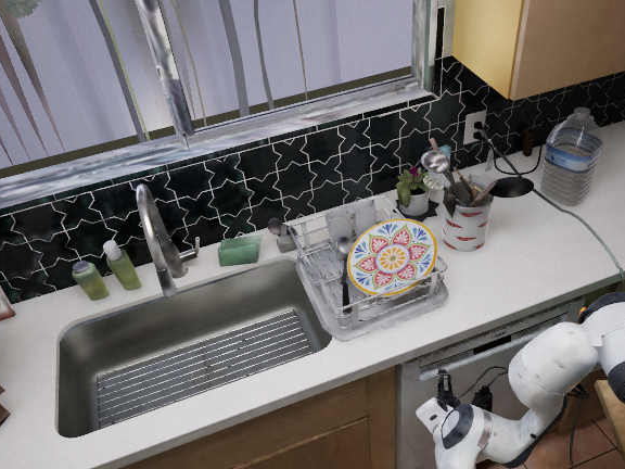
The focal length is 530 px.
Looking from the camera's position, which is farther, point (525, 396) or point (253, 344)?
point (253, 344)

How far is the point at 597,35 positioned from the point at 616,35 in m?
0.068

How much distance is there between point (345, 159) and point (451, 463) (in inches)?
37.97

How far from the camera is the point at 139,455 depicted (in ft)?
4.096

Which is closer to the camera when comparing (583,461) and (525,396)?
(525,396)

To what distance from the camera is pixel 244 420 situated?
1.307 metres

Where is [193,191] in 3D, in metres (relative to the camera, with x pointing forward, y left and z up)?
(1.624, 0.360, 0.130)

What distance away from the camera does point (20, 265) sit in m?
1.578

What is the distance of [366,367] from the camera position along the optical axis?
4.420 ft

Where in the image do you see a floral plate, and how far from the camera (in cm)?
[388,263], 149.5 cm

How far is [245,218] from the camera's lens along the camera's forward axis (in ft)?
5.744

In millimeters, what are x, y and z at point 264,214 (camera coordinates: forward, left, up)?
(1765, 159, 66)

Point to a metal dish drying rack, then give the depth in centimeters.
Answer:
[356,321], 140.6 centimeters

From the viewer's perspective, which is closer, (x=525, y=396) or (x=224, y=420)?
(x=525, y=396)

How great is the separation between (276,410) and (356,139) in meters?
0.862

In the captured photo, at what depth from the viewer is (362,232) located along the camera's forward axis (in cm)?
165.7

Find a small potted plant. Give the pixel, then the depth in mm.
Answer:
[415,188], 1681 mm

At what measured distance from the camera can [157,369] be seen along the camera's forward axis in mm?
1659

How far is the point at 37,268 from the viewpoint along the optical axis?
1604 millimetres

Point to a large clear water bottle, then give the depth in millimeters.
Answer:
[560,173], 1679 millimeters

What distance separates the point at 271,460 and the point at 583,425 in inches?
55.09
